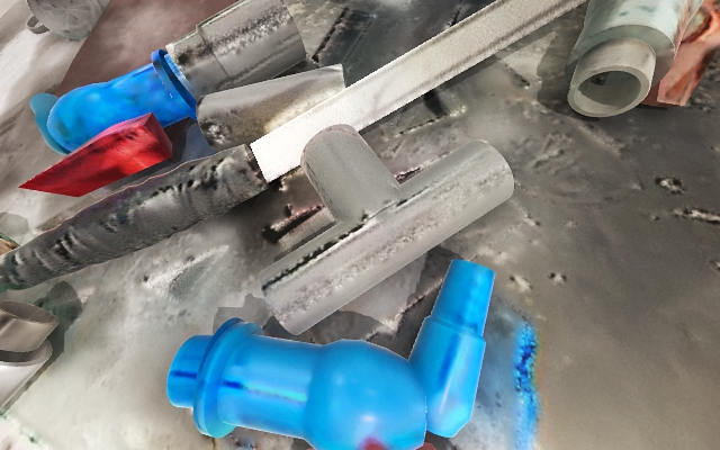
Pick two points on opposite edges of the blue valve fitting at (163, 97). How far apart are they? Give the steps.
Physical size: about 12.3 cm
Endpoints: (52, 149), (300, 35)
Size in the image = sqrt((300 - 52)^2 + (149 - 35)^2) = 273 px
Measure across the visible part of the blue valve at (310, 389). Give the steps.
Physical size: about 7.6 cm
Endpoints: (194, 421), (485, 343)
Size in the image = sqrt((485 - 194)^2 + (421 - 343)^2) = 301 px
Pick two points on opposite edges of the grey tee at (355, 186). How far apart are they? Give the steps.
Physical size: about 5.4 cm
Endpoints: (320, 131), (406, 264)
Size in the image = sqrt((406 - 320)^2 + (264 - 131)^2) = 158 px
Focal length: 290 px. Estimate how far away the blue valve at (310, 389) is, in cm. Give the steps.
Depth = focal length * physical size / size in the image = 290 * 7.6 / 301 = 7.3 cm
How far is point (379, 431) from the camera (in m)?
0.065
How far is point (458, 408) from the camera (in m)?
0.070
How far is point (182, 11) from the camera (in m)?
0.182
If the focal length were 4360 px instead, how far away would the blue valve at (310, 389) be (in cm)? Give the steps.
Depth = focal length * physical size / size in the image = 4360 * 7.6 / 301 = 110.1 cm
